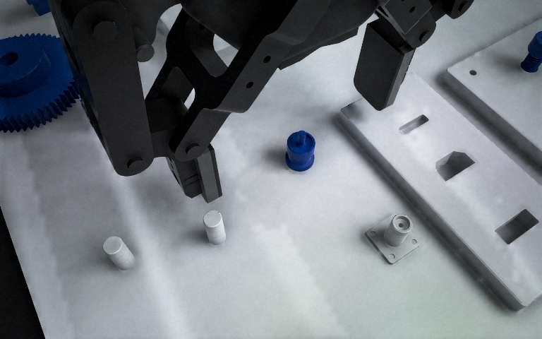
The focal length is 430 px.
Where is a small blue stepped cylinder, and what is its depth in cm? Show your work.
Location: (298, 161)
Edges: (286, 150), (314, 151)
Span in the image = √((314 − 286)² + (151 − 150)²) = 28 px
True span ≈ 1.3 cm
Depth = focal length × true span / span in the image = 430 × 1.3 / 28 = 20.0 cm
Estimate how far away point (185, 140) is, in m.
0.134
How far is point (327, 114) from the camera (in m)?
0.226
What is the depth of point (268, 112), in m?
0.226
